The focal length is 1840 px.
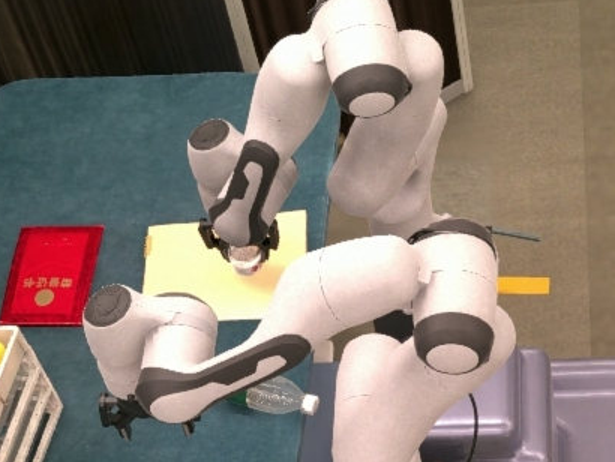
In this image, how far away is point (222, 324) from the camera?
10.579ft

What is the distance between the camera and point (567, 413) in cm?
341.8

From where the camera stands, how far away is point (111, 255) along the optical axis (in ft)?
11.013

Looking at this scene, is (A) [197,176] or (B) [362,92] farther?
(A) [197,176]

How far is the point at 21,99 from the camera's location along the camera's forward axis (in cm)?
363.0

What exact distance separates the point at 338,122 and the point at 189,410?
1127 millimetres

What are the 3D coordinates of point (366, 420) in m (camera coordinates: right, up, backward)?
(0.083, -0.265, -2.573)

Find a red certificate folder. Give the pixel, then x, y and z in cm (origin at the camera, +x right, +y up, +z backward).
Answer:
(62, 264), at (-44.6, -6.1, -334.8)

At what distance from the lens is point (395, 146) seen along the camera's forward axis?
283.8 cm

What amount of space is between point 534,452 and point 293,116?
28.74 inches

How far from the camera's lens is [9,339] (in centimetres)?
301.3

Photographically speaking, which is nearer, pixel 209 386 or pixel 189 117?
pixel 209 386

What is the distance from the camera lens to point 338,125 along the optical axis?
3.471 m

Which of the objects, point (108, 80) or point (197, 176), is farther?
point (108, 80)

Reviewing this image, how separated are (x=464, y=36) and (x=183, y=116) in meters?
0.996

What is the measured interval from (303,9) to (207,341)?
1584mm

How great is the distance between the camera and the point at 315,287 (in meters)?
2.377

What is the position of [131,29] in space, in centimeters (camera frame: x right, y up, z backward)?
(-36.0, 41.2, -375.7)
